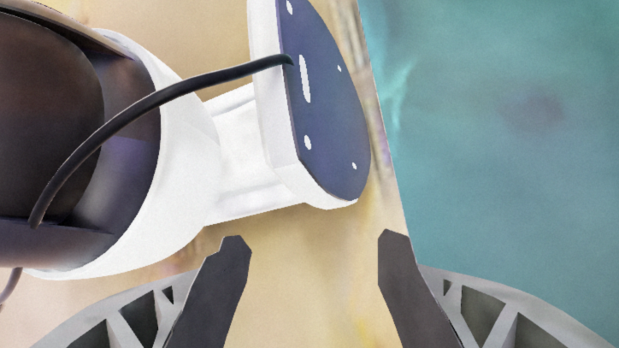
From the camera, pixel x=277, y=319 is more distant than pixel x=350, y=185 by 43 mm.
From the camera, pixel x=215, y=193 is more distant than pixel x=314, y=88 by 47 mm.
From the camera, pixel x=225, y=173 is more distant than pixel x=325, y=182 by 60 mm.
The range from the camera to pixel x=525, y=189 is 246 mm.
